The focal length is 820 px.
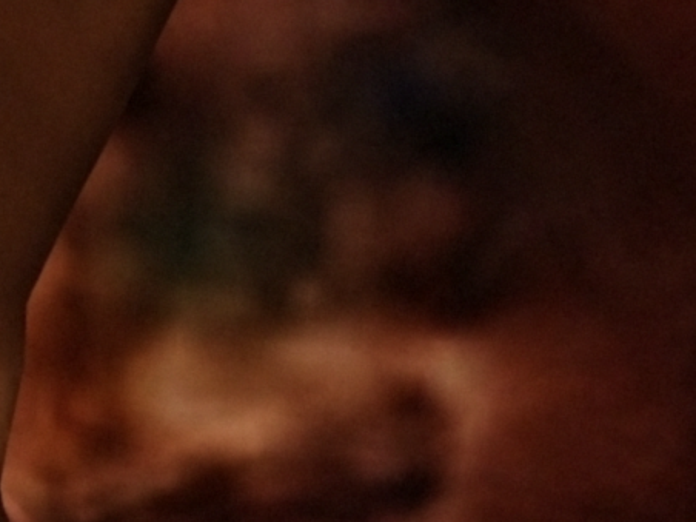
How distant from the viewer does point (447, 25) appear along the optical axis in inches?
3.06

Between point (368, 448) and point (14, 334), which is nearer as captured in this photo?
point (368, 448)

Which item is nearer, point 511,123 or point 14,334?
point 511,123

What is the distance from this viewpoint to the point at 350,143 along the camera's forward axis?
0.273 feet

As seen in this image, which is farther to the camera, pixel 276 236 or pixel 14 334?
pixel 14 334

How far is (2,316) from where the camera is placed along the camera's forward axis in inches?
4.27

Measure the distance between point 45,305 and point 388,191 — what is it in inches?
1.69

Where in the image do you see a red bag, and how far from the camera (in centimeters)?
(327, 282), 8.7 centimeters

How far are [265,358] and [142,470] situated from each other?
20 millimetres

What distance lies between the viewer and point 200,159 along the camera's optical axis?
87 mm

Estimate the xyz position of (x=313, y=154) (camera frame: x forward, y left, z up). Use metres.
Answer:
(0.085, 0.004, 0.011)

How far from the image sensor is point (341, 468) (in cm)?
9.1

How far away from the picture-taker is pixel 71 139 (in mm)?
101

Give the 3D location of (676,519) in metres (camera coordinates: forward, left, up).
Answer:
(0.104, -0.042, -0.033)

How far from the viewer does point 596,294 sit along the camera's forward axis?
87 millimetres

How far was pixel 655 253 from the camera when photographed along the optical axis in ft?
0.279

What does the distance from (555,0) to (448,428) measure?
0.046 metres
